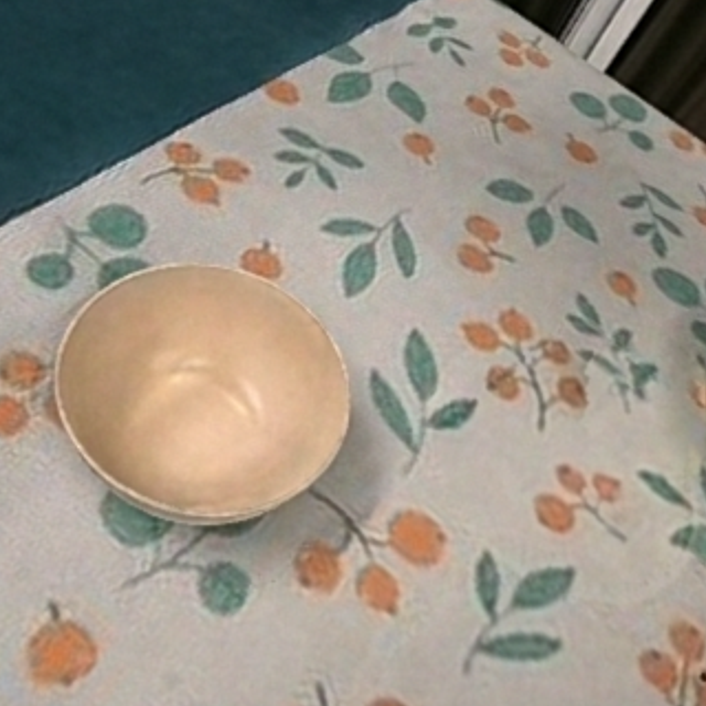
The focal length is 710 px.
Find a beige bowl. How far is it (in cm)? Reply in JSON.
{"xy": [177, 413], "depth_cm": 32.7}
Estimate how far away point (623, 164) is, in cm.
52.7
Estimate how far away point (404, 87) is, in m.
0.509
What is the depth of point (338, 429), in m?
0.290
